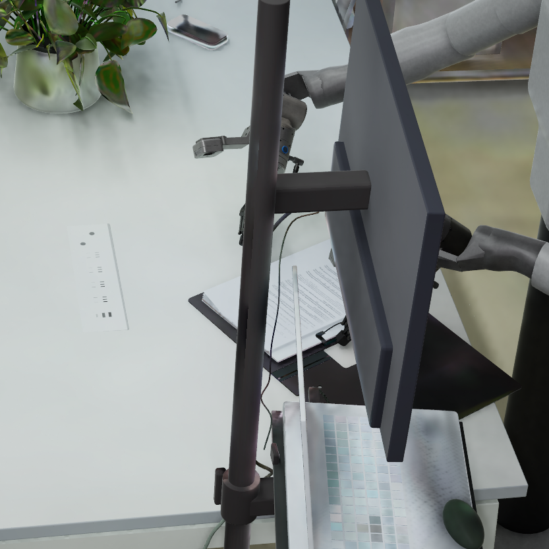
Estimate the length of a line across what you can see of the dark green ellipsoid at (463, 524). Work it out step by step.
Physical size ≈ 4.9 cm
Edge pixels: (448, 533), (478, 516)
Apparent size = √((478 - 448)² + (533 - 516)²) = 34 px
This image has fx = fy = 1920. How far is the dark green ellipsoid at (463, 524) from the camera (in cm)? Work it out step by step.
Depth = focal length × physical size / apparent size = 1920 × 4.9 / 34 = 276.7 cm
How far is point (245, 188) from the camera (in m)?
3.564
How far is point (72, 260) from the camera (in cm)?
334.7
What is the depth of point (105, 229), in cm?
342.6
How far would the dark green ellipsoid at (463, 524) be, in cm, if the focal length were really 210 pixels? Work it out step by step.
Depth = focal length × physical size / apparent size = 210 × 4.9 / 34 = 30.3 cm
